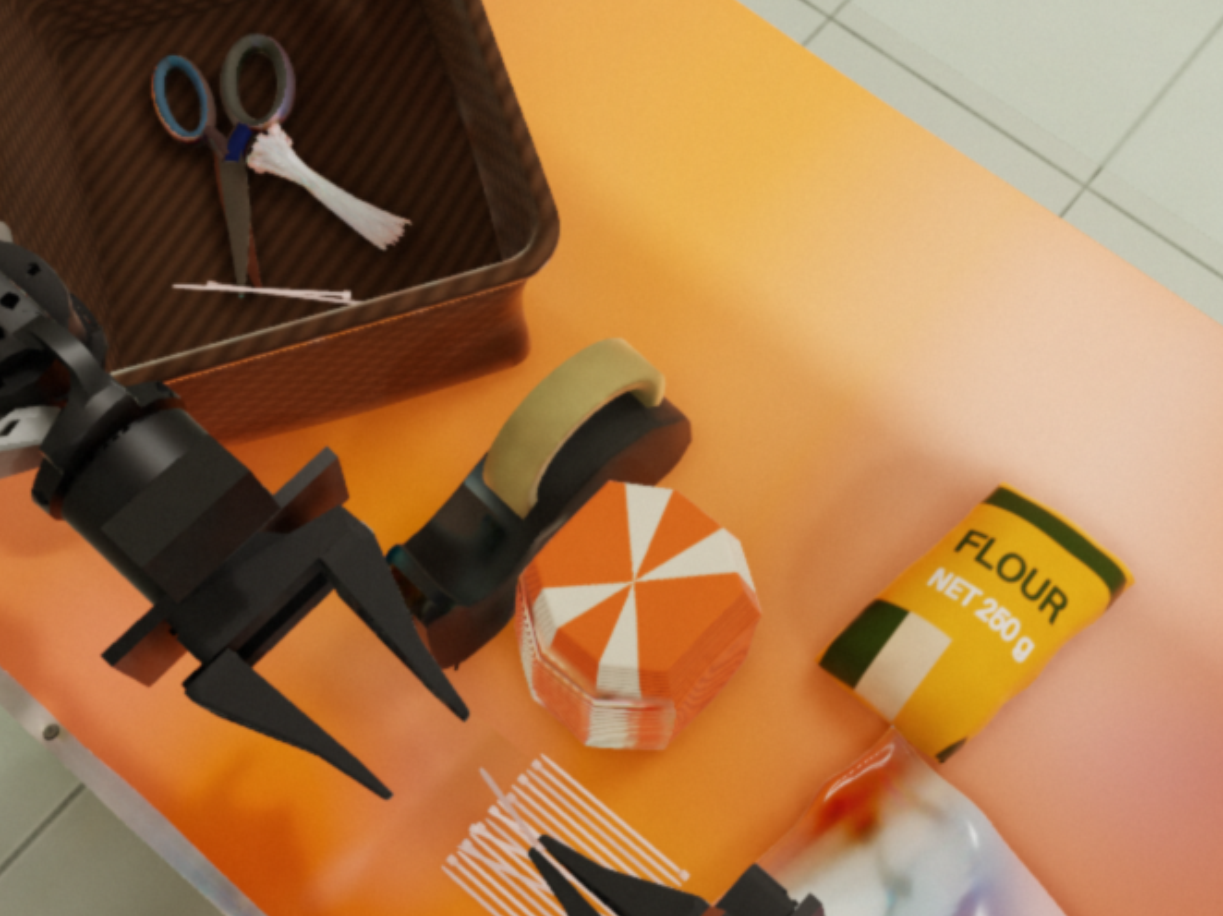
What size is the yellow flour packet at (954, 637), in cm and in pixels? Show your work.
Real size ≈ 14.7 cm
Endpoints: (876, 712), (1076, 522)
Apparent size = sqrt((1076 - 876)^2 + (712 - 522)^2) = 276 px
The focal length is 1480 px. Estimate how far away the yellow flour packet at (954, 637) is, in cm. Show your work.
Distance from the camera = focal length * real size / apparent size = 1480 * 14.7 / 276 = 78.8 cm
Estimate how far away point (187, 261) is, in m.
0.863
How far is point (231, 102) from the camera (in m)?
0.888
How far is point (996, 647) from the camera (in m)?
0.749
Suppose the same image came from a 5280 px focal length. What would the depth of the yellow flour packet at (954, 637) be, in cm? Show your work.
Distance from the camera = focal length * real size / apparent size = 5280 * 14.7 / 276 = 281.2 cm
